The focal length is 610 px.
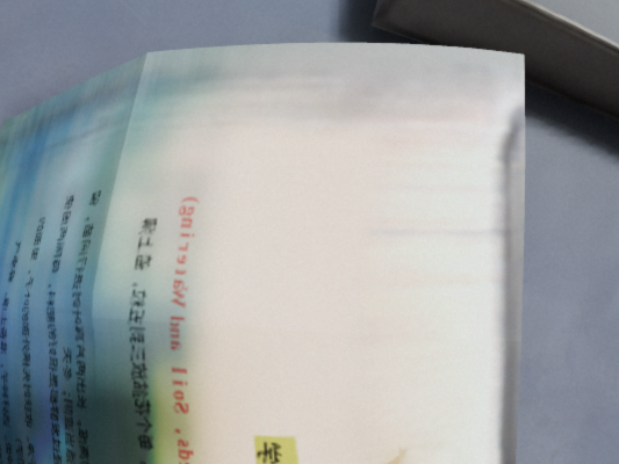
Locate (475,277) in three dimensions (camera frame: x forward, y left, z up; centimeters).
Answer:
(9.2, -2.6, -0.7)

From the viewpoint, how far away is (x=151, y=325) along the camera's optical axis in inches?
3.91

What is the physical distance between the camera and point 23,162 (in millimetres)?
139

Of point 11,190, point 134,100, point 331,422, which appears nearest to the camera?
point 331,422

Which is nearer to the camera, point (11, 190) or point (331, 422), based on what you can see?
point (331, 422)

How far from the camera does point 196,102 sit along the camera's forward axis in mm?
110

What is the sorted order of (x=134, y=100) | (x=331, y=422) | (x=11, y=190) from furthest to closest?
(x=11, y=190)
(x=134, y=100)
(x=331, y=422)

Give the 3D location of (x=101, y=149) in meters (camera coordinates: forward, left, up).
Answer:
(0.115, 0.041, 0.017)

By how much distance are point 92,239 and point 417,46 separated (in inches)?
2.69

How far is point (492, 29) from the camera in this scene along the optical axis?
0.170 m

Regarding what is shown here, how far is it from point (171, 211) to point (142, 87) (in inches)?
1.07

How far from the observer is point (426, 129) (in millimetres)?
100

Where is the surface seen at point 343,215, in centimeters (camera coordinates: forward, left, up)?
(9.8, -0.5, 0.3)

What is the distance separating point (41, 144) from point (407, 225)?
0.091m

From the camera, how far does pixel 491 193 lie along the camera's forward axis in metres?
0.095

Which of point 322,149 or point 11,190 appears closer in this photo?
point 322,149

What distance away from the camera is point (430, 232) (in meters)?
0.095

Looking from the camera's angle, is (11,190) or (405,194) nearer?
(405,194)

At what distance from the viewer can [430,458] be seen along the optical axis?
8.4cm

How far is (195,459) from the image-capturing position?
0.097 meters

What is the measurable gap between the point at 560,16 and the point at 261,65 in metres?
0.094

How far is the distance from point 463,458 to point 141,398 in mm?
55

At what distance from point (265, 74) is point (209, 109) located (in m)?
0.012
